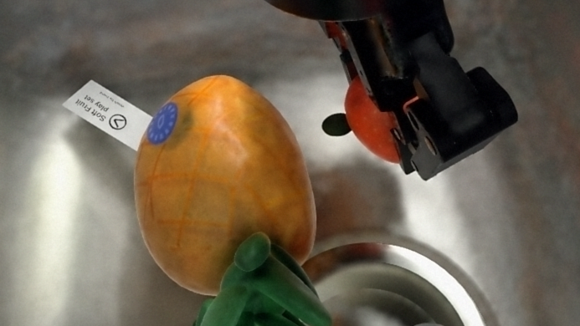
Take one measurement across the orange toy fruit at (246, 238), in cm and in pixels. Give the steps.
Actual size ≈ 6.6 cm
Endpoints: (166, 274), (315, 208)
Apparent size = √((315 - 166)² + (274 - 208)²) = 163 px
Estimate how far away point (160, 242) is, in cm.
23.8
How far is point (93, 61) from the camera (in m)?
0.361
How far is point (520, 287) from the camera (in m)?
0.283
